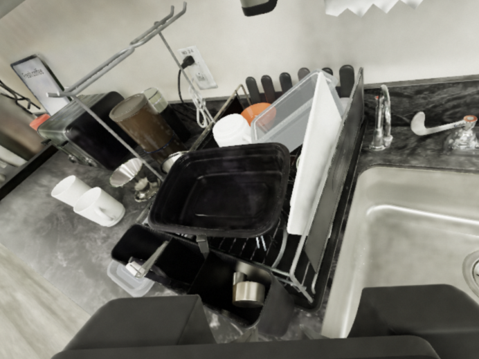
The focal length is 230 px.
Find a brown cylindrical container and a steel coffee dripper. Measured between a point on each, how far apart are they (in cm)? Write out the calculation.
Brown cylindrical container: at (154, 139), depth ≈ 61.2 cm
Steel coffee dripper: at (128, 177), depth ≈ 66.1 cm
Offset in the image plane ≈ 14.2 cm
Depth offset = 66.1 − 61.2 = 4.9 cm
Distance = √(offset in the image plane² + depth offset²) = √(14.2² + 4.9²) = 15.0 cm
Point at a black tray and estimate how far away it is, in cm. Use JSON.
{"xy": [194, 194], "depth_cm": 41.3}
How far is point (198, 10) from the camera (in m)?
0.49
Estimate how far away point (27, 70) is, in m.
0.95
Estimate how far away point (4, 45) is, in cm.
90.2
